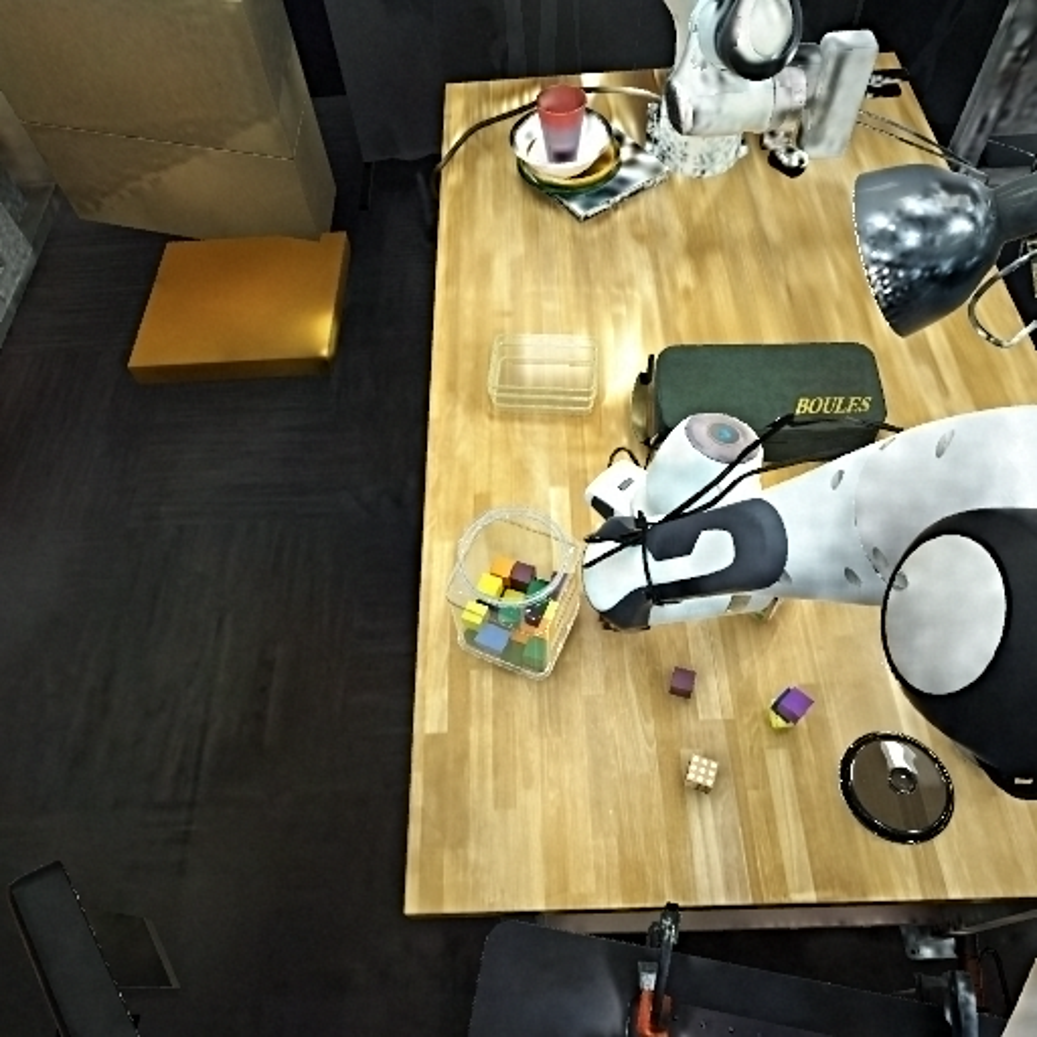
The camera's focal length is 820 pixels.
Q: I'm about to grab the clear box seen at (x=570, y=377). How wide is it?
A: 157 millimetres.
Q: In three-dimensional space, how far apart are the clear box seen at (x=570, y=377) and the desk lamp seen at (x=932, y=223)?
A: 556 millimetres.
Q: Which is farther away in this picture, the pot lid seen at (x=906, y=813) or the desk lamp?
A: The pot lid.
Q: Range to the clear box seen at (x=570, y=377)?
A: 1173 millimetres.
